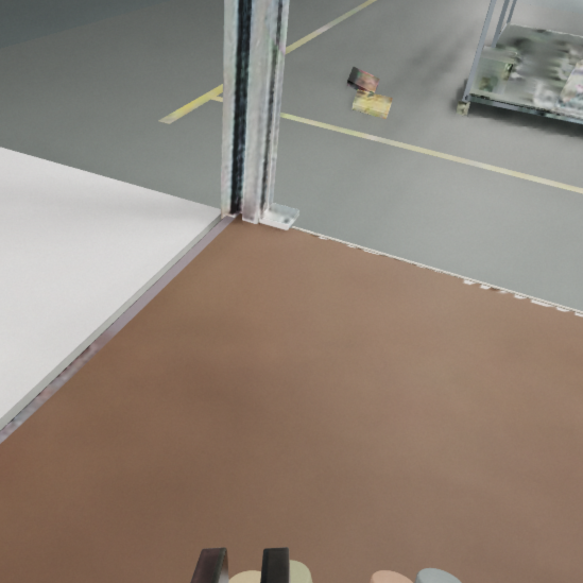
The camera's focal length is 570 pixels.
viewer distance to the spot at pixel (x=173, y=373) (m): 0.384
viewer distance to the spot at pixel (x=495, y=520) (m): 0.317
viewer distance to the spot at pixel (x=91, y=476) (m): 0.314
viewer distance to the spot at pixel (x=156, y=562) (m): 0.279
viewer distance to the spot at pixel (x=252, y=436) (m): 0.347
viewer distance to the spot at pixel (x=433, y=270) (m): 0.521
